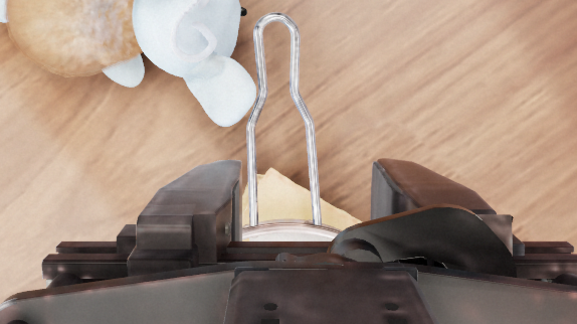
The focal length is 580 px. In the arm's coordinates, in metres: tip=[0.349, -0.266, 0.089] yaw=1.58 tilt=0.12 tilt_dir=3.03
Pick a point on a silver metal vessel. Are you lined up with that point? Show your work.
Silver metal vessel: pixel (285, 229)
Going straight down, the gripper lands at: (295, 172)
Offset right in the picture ≈ -0.004 m
Offset up in the picture ≈ -0.013 m
Picture right, in the arm's axes = (cos(yaw), sin(yaw)) = (cos(1.58), sin(1.58)) = (-0.009, 1.000)
Picture up, in the arm's axes = (-sin(yaw), cos(yaw)) = (-1.000, -0.009)
Move = offset right × picture right + offset up × picture up = -0.004 × (-0.009, 1.000) + (-0.013) × (-1.000, -0.009) = (0.013, -0.004) m
Target = tip + move = (0.349, -0.266) + (0.013, -0.004) = (0.362, -0.270) m
Length of the move = √(0.013² + (-0.004)²) = 0.014 m
Lined up (within 0.02 m)? 0.014 < 0.02, so yes
